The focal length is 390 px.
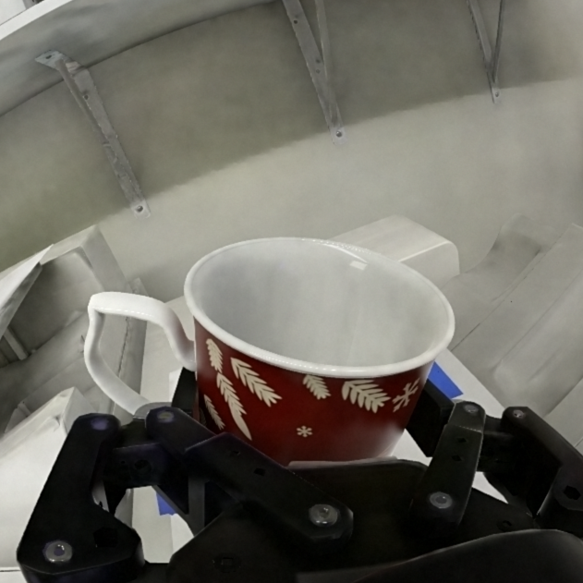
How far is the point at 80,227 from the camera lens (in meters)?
0.64

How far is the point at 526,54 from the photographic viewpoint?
2.361 feet

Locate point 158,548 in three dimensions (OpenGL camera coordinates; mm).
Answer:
(-82, -170, -209)

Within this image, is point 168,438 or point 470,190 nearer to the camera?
point 168,438

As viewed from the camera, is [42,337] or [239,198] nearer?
[42,337]

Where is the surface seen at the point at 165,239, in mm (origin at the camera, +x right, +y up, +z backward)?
(-229, 97, -691)

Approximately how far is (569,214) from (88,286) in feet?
3.97

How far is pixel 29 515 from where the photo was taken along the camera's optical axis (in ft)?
0.66

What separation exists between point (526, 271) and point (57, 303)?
56.0 centimetres

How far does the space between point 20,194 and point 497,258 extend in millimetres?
769

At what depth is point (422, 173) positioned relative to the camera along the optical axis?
30.52 inches

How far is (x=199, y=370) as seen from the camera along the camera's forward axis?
0.411ft

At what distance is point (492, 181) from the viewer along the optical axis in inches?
32.71

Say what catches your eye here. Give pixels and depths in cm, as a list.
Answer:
- red mug [353,334]: 18.0 cm

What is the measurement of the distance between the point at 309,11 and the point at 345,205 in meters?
0.38

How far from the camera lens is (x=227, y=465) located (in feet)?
0.26

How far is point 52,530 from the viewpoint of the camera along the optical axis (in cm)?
5.4
